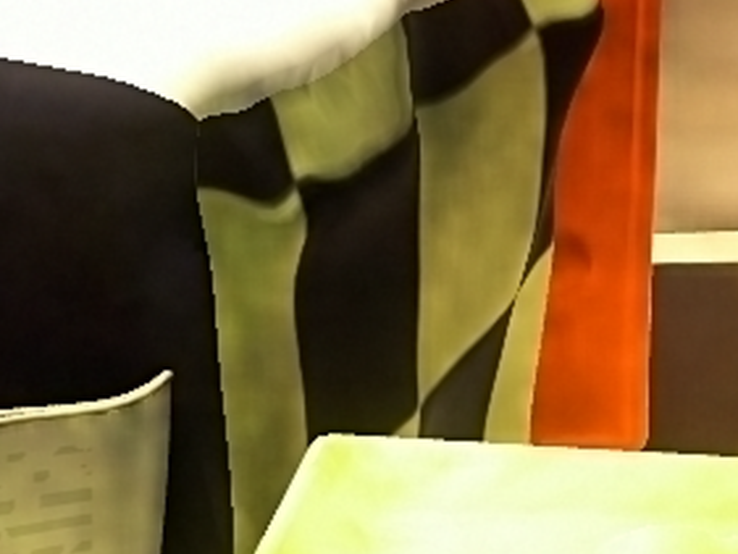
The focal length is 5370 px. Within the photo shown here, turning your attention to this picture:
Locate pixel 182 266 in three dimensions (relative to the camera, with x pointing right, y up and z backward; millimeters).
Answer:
(-14, 1, -402)

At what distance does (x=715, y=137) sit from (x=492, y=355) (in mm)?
129

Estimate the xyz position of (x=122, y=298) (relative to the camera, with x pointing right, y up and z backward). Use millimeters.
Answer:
(-19, -2, -404)

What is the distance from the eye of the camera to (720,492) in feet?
1.265

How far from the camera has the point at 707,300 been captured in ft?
1.877

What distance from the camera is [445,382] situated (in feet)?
1.479

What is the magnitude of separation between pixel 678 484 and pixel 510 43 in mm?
76

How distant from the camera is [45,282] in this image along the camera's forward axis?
1.330ft

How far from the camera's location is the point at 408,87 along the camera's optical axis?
17.05 inches

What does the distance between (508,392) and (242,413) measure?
0.071m

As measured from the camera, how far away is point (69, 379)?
0.408m

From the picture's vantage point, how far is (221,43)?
1.342ft

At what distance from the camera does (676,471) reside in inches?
15.25

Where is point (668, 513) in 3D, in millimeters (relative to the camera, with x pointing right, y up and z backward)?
(21, -17, -384)

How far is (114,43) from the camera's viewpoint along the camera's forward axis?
1.320 ft
